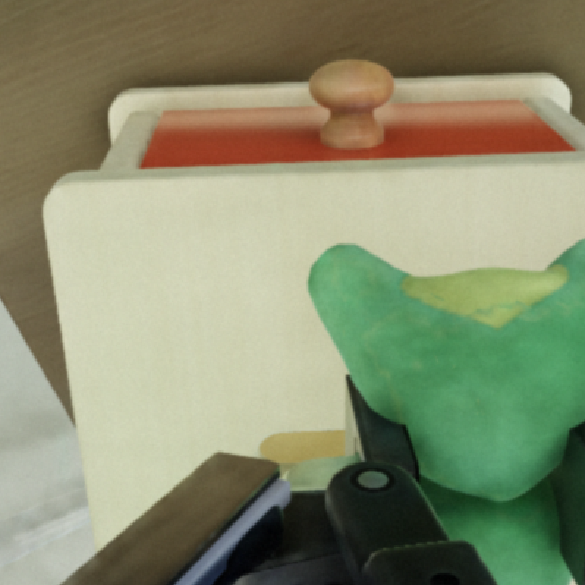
- Depth of the green doll at x=481, y=345 from the viewer?
1) 13.8 cm
2) 43.2 cm
3) 24.4 cm
- 1)
- Which one is closer to the lens, the spot at pixel x=440, y=181 or the spot at pixel x=574, y=491, in this image?
1) the spot at pixel x=440, y=181
2) the spot at pixel x=574, y=491
- 2)
- Checking: how far is the spot at pixel x=506, y=541 from my camera right now?
1) 117.4 cm
2) 29.4 cm
3) 58.8 cm
4) 14.7 cm
- 4)
- What distance separates the spot at pixel x=538, y=229 from the camera?
1) 35.3 cm
2) 21.9 cm
- 2)
